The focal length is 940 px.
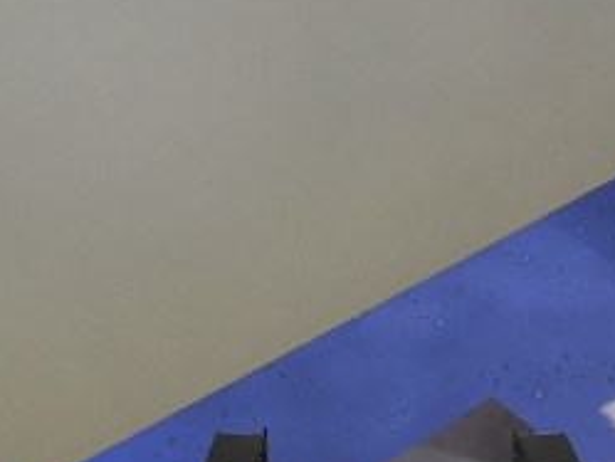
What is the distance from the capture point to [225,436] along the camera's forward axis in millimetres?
158

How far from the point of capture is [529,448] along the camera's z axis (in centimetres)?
15.2

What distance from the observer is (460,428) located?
36.9 centimetres

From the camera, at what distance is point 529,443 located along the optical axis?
0.154 meters
